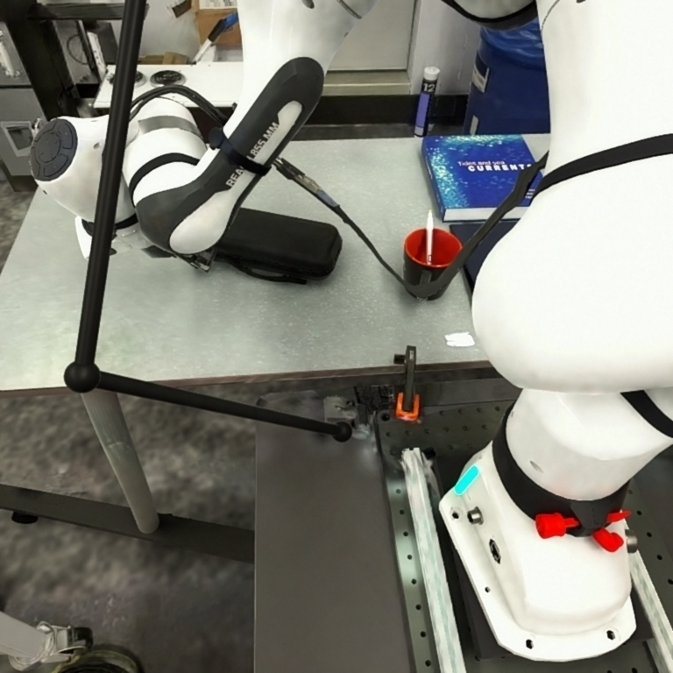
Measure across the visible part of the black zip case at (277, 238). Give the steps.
True size ≈ 11.8 cm
Edge pixels: (269, 281), (282, 214)
Size in pixels = sqrt((282 - 269)^2 + (281 - 214)^2) = 68 px
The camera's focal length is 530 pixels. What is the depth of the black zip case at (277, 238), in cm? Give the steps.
Distance = focal length * true size / size in pixels = 530 * 11.8 / 68 = 92.0 cm
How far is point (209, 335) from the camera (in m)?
0.807
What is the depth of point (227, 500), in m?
1.419
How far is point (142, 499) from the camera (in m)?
1.123
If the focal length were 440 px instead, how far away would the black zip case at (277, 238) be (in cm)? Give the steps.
Distance = focal length * true size / size in pixels = 440 * 11.8 / 68 = 76.4 cm
